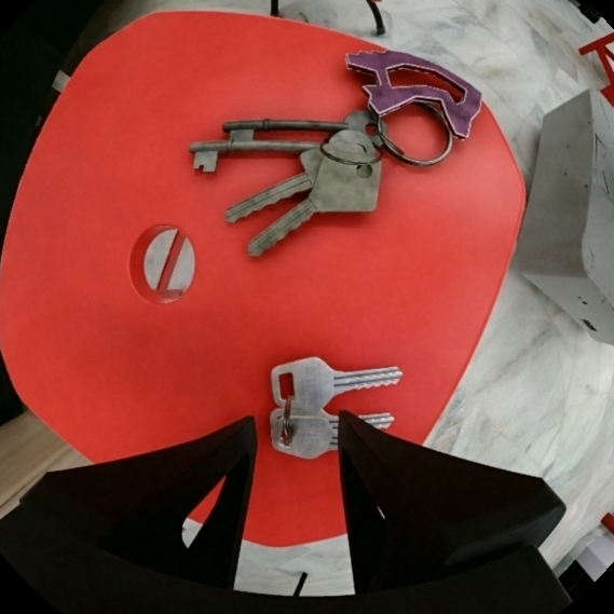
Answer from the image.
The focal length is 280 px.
Compared with the fingertips, the keys at pixel (x=346, y=181) sit off to the side by 1.8 cm to the right.
Compared with the fingertips, the silver keys at pixel (x=302, y=442) sit off to the side by 0.2 cm to the right.
Compared with the fingertips, point (x=451, y=172) sits off to the side by 6.4 cm to the right.
Compared with the fingertips, point (x=260, y=421) sits off to the side by 1.6 cm to the left.
Compared with the fingertips, point (x=305, y=326) sits off to the side by 0.3 cm to the right.
The forward distance from the fingertips along the tool axis to the silver keys at pixel (x=302, y=442) is 0.7 cm.
According to the wrist camera, point (x=451, y=172) sits relative to the claw's center line at 9.8 cm up.
